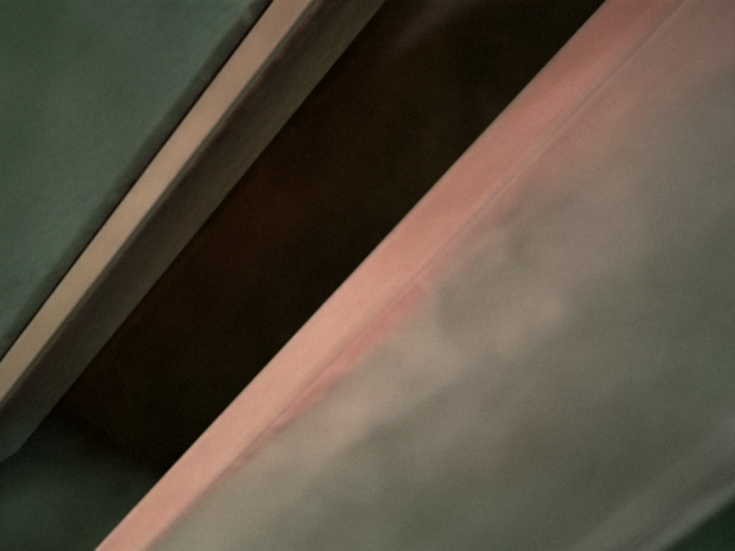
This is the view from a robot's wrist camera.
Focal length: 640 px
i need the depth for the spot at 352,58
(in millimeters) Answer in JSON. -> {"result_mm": 693}
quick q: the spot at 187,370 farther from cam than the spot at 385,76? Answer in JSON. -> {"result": true}
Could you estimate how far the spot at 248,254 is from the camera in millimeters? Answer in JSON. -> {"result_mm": 773}
